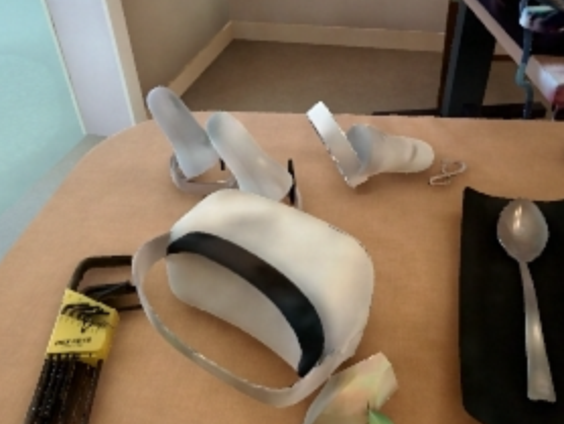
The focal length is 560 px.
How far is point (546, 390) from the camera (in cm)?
37.6
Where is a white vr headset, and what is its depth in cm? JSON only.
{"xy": [258, 260], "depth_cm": 39.2}
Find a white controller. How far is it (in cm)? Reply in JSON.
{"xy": [226, 143], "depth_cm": 49.8}
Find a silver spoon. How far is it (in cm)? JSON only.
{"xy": [522, 232], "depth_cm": 50.3}
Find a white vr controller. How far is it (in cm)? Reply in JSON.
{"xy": [408, 155], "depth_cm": 58.6}
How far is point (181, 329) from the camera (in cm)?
46.9
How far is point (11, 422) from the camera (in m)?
0.411
